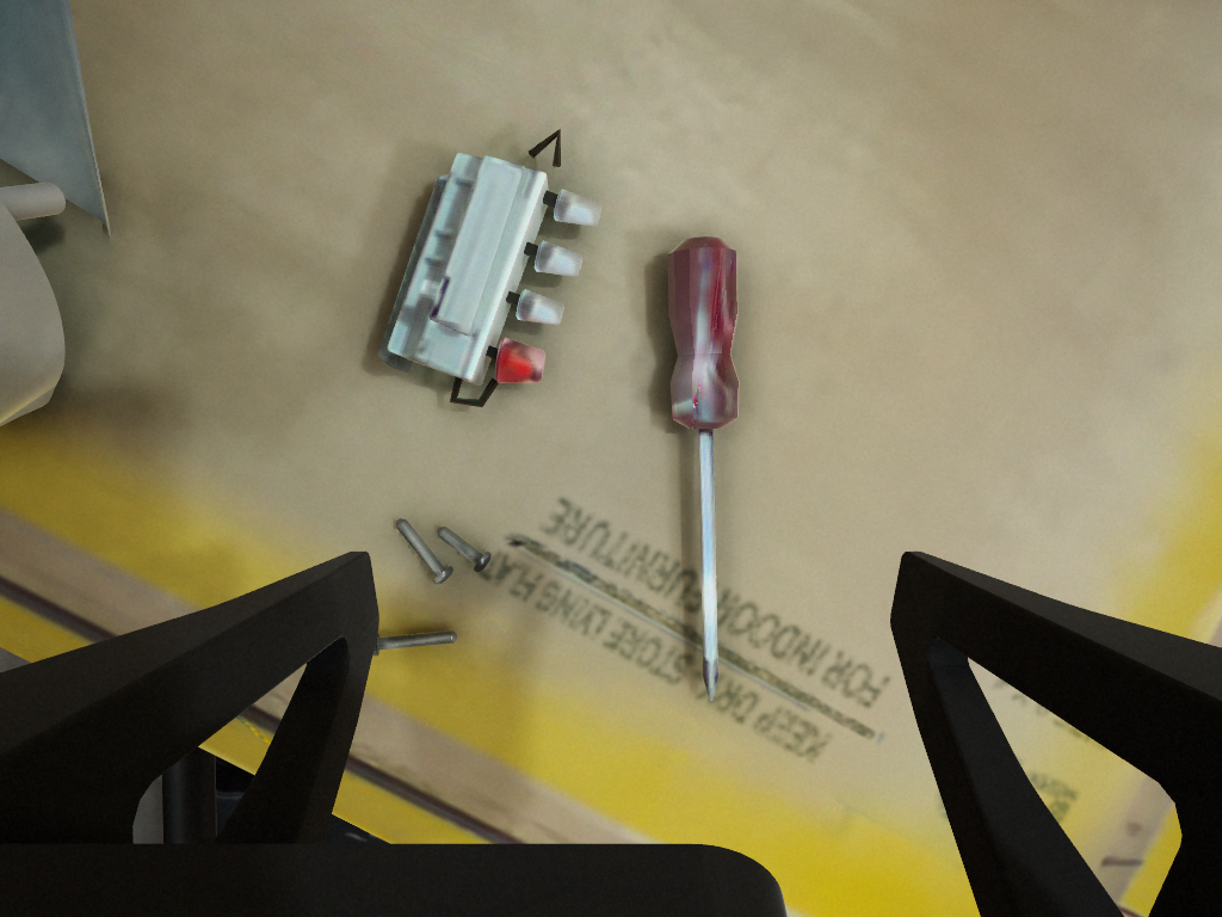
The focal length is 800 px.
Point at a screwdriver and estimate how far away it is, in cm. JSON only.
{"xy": [699, 374], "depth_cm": 23.2}
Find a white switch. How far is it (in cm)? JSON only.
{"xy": [480, 202], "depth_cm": 21.9}
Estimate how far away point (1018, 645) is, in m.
0.09
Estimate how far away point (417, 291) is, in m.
0.22
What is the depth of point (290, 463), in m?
0.25
